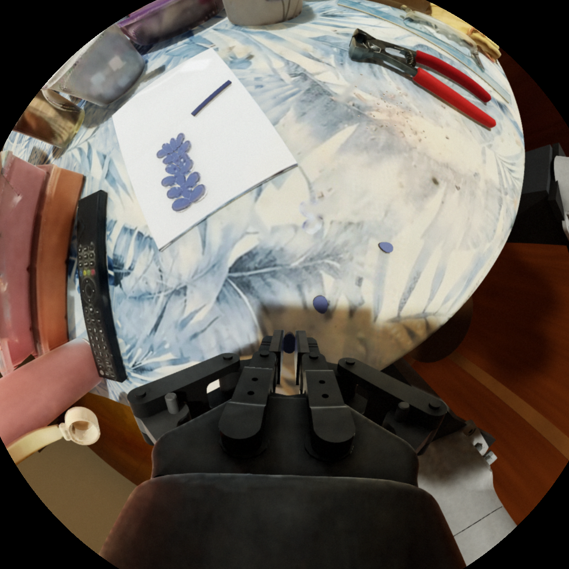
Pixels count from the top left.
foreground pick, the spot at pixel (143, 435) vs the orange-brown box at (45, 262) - The spot at pixel (143, 435).
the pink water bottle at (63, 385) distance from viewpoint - 13.8 cm.
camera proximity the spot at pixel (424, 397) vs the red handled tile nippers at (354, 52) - The spot at pixel (424, 397).
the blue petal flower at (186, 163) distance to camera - 16.8 cm.
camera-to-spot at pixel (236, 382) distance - 10.2 cm.
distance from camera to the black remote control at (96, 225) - 17.0 cm.
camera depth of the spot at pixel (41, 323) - 15.5 cm.
